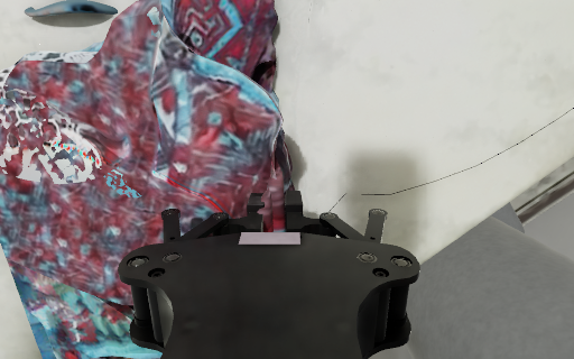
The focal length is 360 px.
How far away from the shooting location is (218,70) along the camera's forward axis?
6.02 inches

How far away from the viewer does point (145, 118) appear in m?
0.165

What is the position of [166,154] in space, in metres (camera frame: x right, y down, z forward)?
(-0.057, -0.012, 0.169)

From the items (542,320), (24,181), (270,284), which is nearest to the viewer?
(270,284)

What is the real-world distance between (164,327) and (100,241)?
0.342ft

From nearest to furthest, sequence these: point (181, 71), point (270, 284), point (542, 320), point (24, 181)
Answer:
point (270, 284) < point (181, 71) < point (24, 181) < point (542, 320)

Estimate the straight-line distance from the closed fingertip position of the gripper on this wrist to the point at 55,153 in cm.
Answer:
11.2

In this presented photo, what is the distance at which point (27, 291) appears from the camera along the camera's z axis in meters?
0.204

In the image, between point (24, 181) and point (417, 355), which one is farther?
point (417, 355)

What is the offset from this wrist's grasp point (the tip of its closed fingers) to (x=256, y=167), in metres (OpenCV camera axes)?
(-0.009, -0.019, -0.010)

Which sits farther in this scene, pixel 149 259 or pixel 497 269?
pixel 497 269

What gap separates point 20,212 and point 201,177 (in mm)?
105

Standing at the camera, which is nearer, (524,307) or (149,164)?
(149,164)

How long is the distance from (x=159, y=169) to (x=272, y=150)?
0.056 metres

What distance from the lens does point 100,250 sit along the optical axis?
0.187m

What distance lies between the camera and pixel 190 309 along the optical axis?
0.089m

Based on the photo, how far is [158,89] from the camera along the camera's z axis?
0.160 meters

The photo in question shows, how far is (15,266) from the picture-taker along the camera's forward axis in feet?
0.660

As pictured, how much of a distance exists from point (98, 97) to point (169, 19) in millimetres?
55

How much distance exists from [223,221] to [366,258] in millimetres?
60

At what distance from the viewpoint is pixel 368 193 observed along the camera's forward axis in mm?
222

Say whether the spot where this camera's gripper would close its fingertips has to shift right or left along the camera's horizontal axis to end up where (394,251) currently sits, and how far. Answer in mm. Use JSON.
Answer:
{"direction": "right", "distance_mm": 39}

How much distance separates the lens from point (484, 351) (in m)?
0.230

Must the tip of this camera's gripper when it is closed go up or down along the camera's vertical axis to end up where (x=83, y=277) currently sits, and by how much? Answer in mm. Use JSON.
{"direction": "down", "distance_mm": 40}

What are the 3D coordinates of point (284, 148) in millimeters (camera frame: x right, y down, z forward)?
(-2, -18, 212)

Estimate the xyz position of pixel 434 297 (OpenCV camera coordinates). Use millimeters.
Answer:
(123, 99, 299)

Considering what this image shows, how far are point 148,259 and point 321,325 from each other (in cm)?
5.9
